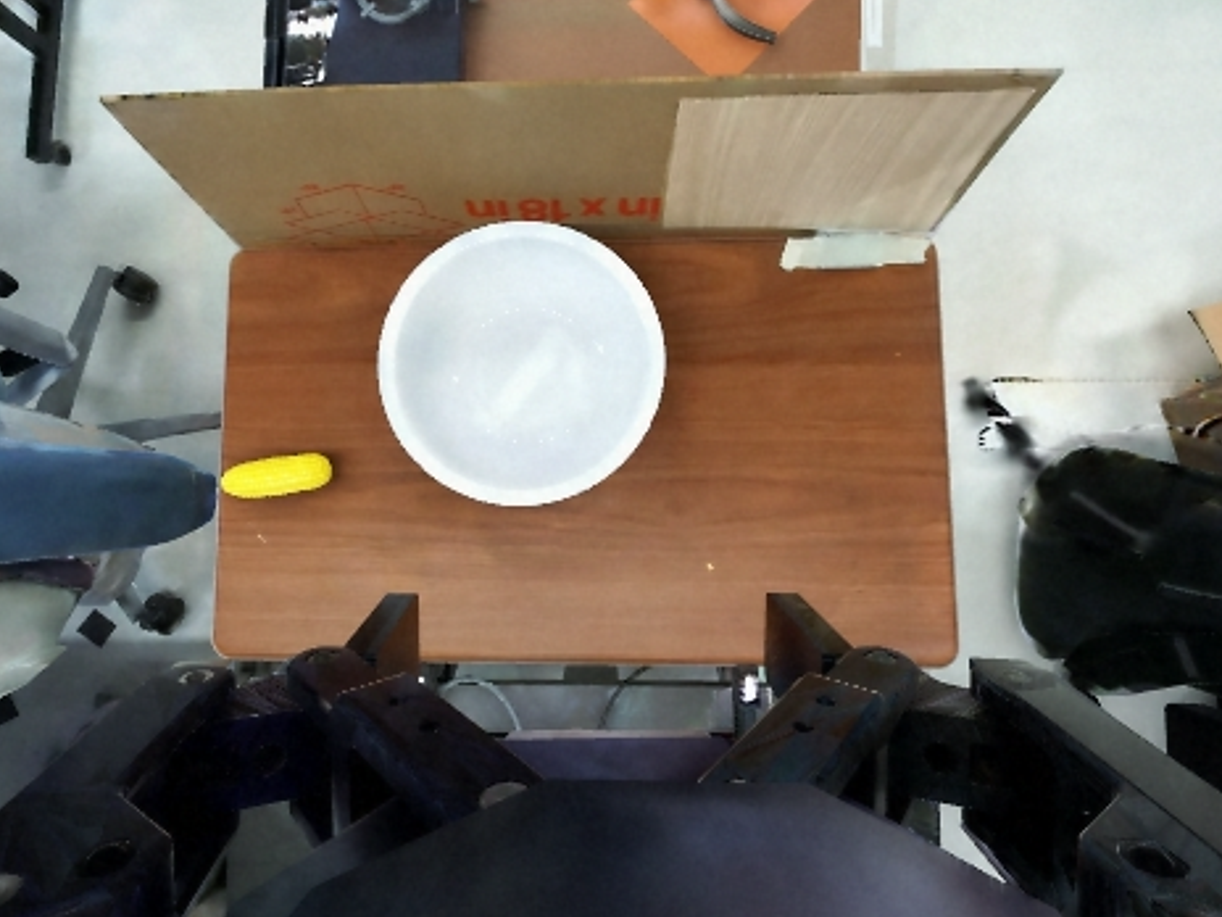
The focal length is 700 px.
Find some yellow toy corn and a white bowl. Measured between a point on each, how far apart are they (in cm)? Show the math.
Yellow toy corn: at (264, 480), depth ≈ 55.1 cm
White bowl: at (491, 328), depth ≈ 57.7 cm
Gap across the image ≈ 21.6 cm
Depth gap = 57.7 − 55.1 = 2.6 cm
Straight-line distance = √(gap across the image² + depth gap²) = √(21.6² + 2.6²) = 21.8 cm
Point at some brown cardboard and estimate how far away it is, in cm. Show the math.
Location: (409, 159)
Edge pixels: (163, 169), (1000, 148)
Size in the image = √((1000 − 163)² + (169 − 148)²) = 837 px
Real size ≈ 60.0 cm
Depth = focal length × real size / size in the image = 700 × 60.0 / 837 = 50.2 cm
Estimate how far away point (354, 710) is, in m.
0.094
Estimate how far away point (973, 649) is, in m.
1.265
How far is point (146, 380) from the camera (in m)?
1.402
